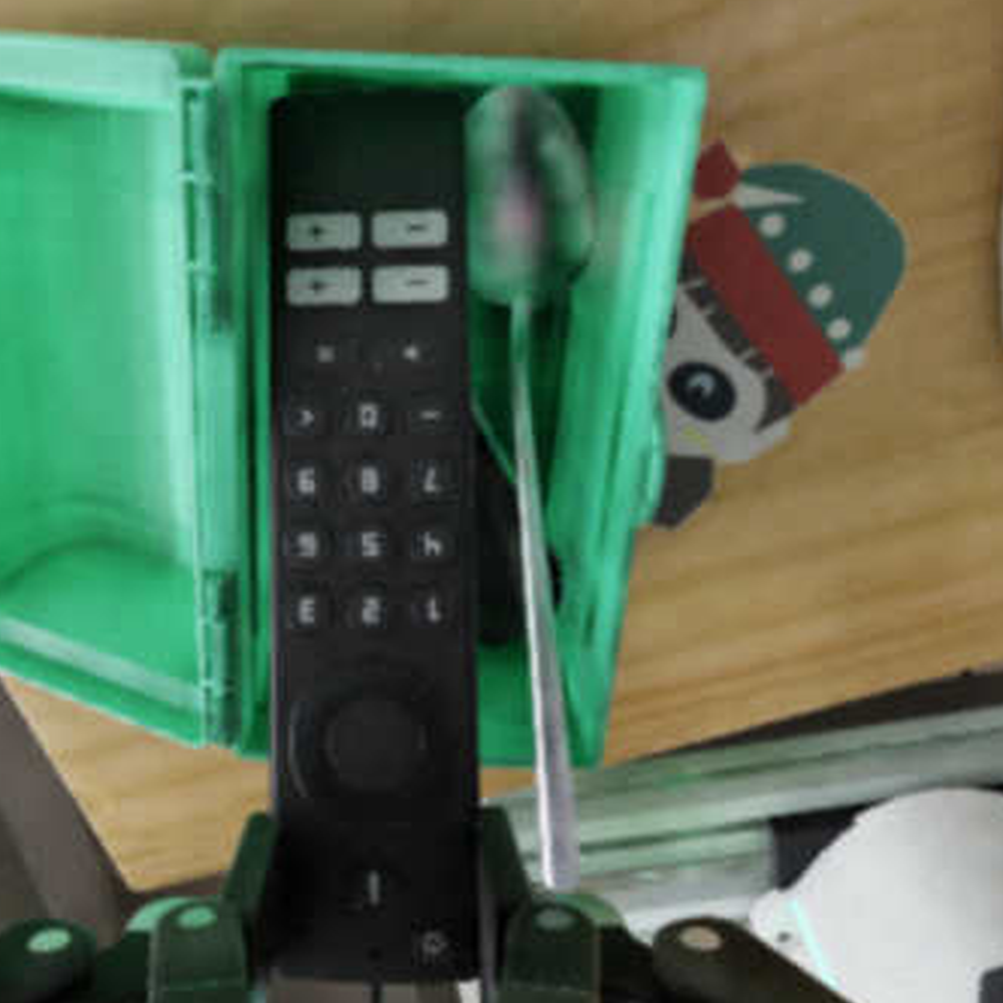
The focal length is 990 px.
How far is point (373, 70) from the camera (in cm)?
16.3
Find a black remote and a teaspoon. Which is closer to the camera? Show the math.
Black remote: pixel (379, 859), depth ≈ 16.9 cm
Teaspoon: pixel (539, 216), depth ≈ 21.3 cm
Depths: 16.9 < 21.3
Answer: black remote
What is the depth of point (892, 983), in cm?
45.4
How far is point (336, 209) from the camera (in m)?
0.18
